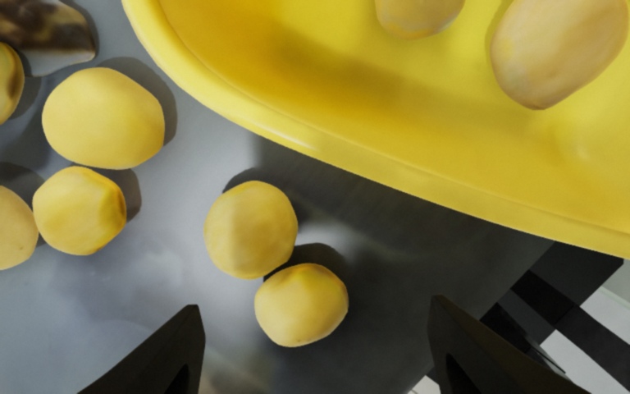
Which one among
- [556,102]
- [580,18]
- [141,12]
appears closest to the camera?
[141,12]

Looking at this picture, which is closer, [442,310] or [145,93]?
[442,310]

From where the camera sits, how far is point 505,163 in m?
0.150

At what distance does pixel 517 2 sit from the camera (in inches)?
6.10

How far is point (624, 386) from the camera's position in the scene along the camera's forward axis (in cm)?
46.8

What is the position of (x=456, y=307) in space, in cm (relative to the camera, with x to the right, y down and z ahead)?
(3.5, 2.7, 9.4)

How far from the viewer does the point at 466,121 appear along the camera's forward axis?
177 mm

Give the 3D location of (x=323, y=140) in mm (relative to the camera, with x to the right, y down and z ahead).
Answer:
(2, -13, 91)

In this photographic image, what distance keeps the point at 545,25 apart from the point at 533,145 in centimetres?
5.5

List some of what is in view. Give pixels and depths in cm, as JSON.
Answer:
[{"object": "yellow potato", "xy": [304, 301], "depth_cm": 17.4}]

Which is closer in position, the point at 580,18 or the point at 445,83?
the point at 580,18

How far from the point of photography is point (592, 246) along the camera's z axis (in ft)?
0.320

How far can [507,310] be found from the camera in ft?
3.221

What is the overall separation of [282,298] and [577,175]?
0.138 meters

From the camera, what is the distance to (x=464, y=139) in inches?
6.32

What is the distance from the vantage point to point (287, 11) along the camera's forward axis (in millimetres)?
170

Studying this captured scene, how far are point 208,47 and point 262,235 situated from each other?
7.9 cm

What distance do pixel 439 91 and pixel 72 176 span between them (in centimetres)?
17.0
